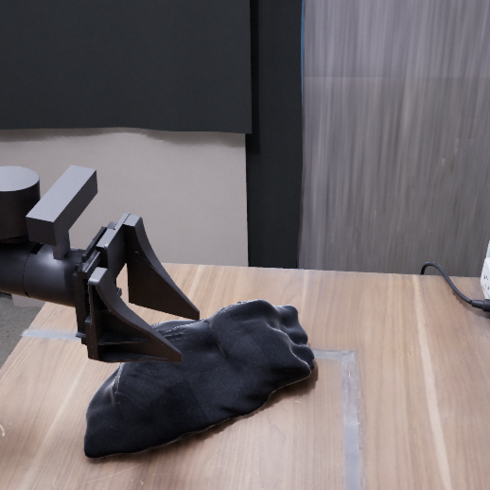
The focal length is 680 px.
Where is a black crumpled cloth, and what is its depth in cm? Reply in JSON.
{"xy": [213, 352], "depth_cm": 84.0}
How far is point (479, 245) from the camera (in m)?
2.305
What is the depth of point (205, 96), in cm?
205.4
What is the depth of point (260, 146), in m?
2.190
